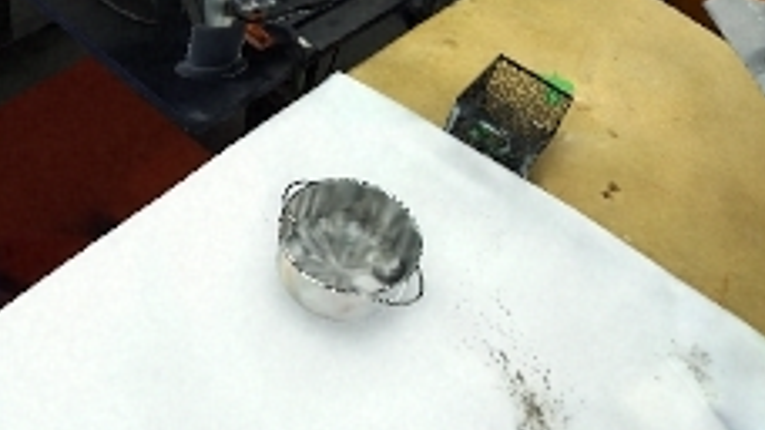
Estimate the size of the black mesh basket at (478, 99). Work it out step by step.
Real size ≈ 11.2 cm
Opposite edges: (466, 88), (553, 140)
Size in the image = √((553 − 466)² + (140 − 88)²) = 101 px
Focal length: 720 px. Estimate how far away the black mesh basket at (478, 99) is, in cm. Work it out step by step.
Distance from the camera = focal length × real size / size in the image = 720 × 11.2 / 101 = 79.8 cm
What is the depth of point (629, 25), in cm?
105.5
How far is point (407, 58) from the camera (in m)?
0.862
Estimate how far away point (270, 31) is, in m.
0.777
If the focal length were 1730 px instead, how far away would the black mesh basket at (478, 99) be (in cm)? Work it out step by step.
Distance from the camera = focal length × real size / size in the image = 1730 × 11.2 / 101 = 191.8 cm
